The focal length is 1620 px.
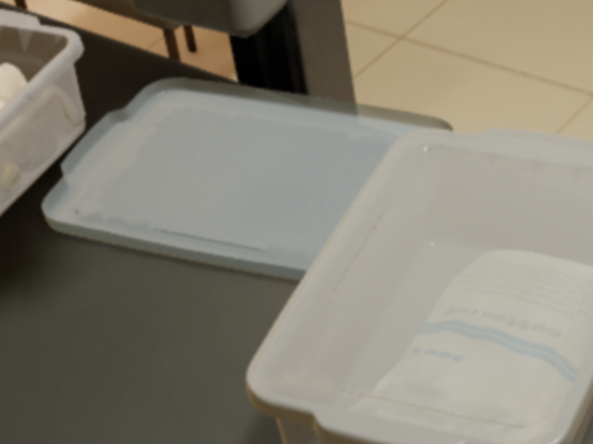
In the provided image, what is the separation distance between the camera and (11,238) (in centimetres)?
173.5

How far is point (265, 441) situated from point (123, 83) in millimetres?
638

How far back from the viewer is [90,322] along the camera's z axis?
160.8 centimetres

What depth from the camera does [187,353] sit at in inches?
61.12

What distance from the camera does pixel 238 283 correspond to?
1.623 metres

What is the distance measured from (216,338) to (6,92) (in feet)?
1.455

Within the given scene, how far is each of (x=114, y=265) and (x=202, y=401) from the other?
0.236 metres

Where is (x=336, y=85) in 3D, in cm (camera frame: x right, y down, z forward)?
(5.0, -16.9, 200.2)

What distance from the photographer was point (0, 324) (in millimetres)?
1626

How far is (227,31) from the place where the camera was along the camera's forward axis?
1.769 metres

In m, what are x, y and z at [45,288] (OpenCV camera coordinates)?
(-0.252, 0.067, 1.660)

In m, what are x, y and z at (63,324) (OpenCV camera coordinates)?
(-0.227, 0.100, 1.612)

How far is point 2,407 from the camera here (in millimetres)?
1532

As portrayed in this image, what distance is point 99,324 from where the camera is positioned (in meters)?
1.604

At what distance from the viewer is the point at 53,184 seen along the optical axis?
1.801 m
